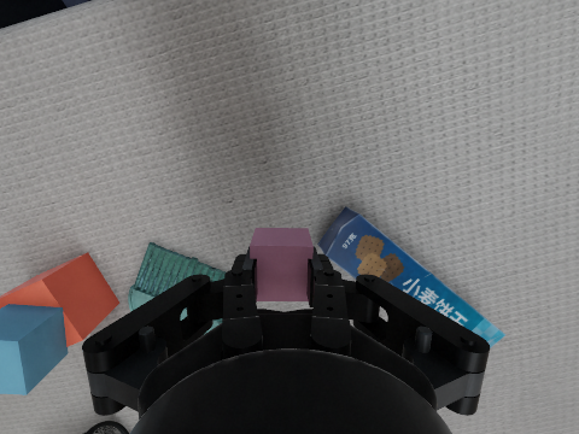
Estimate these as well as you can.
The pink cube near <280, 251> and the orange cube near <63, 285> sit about 25 centimeters from each other.
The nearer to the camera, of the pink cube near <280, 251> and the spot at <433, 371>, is the spot at <433, 371>.
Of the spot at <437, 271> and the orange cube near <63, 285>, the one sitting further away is the spot at <437, 271>.
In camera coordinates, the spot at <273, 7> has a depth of 28 centimeters.
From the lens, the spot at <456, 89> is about 30 centimeters away.
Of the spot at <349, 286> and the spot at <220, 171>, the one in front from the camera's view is the spot at <349, 286>.
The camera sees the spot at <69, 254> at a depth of 33 centimeters.
